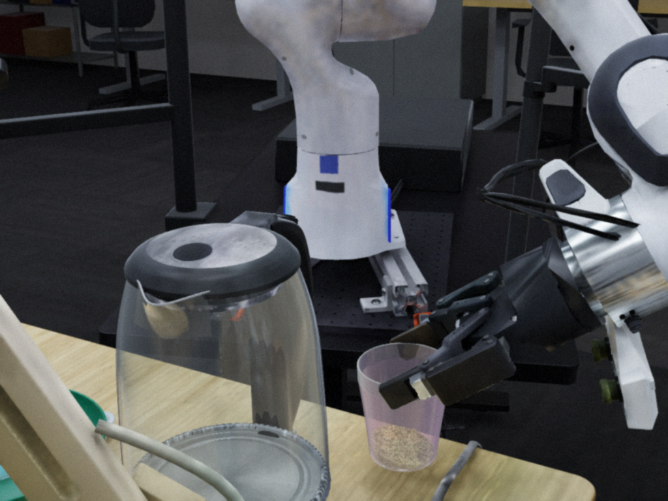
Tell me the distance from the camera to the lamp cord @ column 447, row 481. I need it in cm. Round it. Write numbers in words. seventy-four centimetres
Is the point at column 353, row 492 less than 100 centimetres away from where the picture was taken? yes
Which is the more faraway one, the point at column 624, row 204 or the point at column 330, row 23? the point at column 330, row 23
